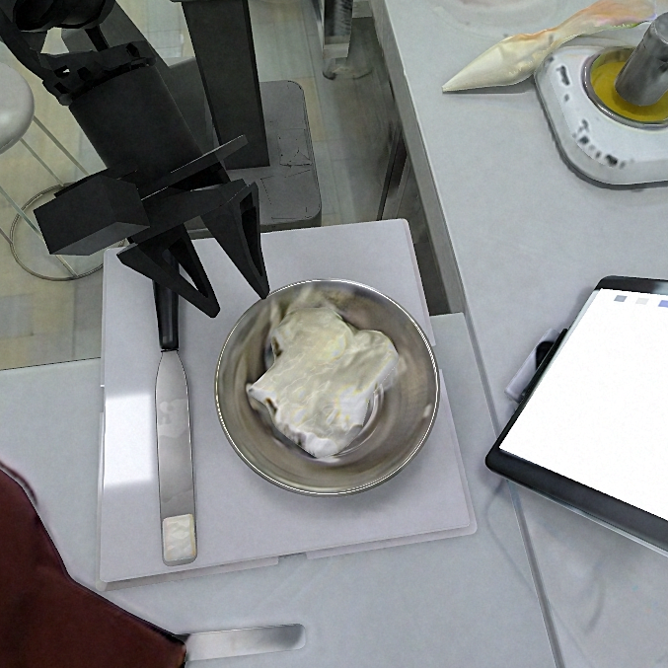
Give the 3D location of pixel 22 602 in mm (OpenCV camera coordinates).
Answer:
(-267, 230, 377)

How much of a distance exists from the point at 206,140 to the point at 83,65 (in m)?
1.01

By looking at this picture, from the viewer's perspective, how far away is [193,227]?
3.854 ft

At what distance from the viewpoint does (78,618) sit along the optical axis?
0.37 meters

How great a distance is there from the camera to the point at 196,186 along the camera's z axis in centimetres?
31.3

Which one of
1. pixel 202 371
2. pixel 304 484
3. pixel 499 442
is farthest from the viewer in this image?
pixel 202 371

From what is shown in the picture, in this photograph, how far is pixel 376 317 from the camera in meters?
0.43

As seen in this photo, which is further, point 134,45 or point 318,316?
point 318,316

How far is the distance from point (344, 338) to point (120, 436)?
235mm

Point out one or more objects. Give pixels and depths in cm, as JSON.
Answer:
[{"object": "cream utensil", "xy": [496, 61], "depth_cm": 58.9}, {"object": "steel spatula", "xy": [179, 484], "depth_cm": 41.2}]

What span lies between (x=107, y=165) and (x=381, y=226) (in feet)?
1.03

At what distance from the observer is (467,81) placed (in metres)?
0.60

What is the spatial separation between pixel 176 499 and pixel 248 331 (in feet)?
0.55

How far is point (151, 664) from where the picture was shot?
1.213ft

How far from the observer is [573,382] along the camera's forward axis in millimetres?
423

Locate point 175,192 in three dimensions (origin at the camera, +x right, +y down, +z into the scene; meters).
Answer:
(-0.095, -0.084, 0.274)

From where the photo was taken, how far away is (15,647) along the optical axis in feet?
1.18

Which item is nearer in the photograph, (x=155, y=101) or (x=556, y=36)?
(x=155, y=101)
